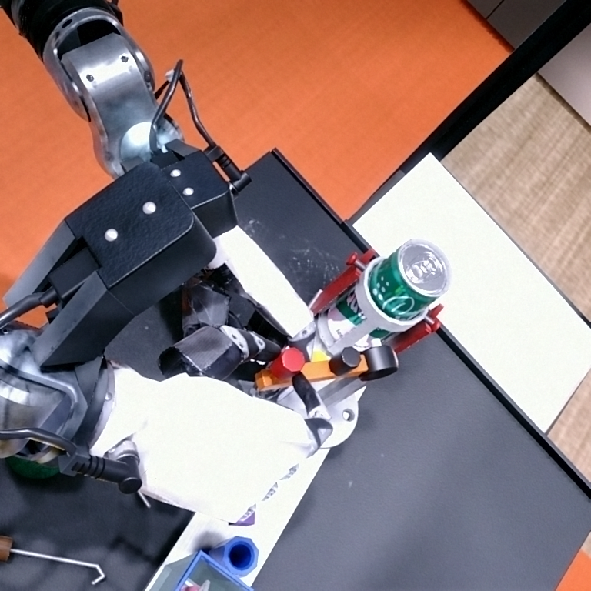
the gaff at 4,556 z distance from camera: 24 inches
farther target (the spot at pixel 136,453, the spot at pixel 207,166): the spot at pixel 207,166
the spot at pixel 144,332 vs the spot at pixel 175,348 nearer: the spot at pixel 175,348
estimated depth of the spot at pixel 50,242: 15 inches
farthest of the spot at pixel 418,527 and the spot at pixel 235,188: the spot at pixel 418,527
